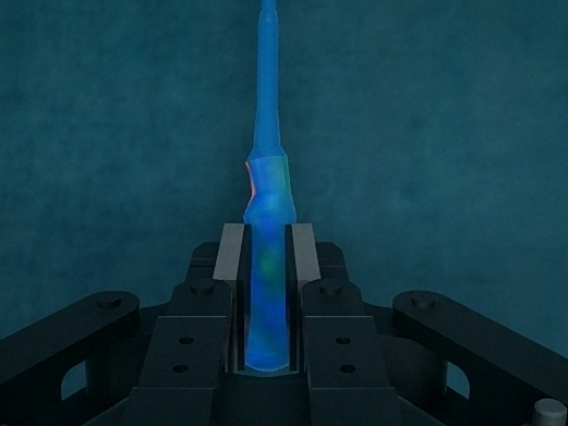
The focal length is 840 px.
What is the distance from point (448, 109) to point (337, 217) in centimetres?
4.7

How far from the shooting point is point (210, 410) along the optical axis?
0.383ft

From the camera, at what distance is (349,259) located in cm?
24.8

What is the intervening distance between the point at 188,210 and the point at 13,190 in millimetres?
53

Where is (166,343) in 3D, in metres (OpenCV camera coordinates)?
(-0.020, 0.022, 0.139)

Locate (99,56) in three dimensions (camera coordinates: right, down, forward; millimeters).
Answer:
(-56, -48, 254)

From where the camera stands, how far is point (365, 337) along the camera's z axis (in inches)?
5.57

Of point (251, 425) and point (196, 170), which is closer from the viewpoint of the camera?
point (251, 425)

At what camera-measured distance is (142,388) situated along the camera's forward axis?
0.401 feet

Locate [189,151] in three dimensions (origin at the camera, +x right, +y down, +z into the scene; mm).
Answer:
(-29, -18, 251)

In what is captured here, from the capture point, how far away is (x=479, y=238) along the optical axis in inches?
9.79

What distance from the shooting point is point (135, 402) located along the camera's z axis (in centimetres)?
11.8

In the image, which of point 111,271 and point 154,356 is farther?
point 111,271

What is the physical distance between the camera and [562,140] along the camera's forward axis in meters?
0.251

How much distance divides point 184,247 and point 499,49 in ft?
0.370

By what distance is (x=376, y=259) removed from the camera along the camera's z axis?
248 millimetres

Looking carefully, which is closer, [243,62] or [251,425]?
[251,425]

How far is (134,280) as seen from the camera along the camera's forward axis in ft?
0.812

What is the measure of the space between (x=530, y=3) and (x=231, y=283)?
0.141 metres

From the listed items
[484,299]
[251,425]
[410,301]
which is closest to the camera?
[251,425]

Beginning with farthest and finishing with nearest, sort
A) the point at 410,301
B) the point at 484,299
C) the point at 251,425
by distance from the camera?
1. the point at 484,299
2. the point at 410,301
3. the point at 251,425

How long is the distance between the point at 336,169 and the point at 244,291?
0.258ft

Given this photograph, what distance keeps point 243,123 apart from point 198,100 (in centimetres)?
1.5
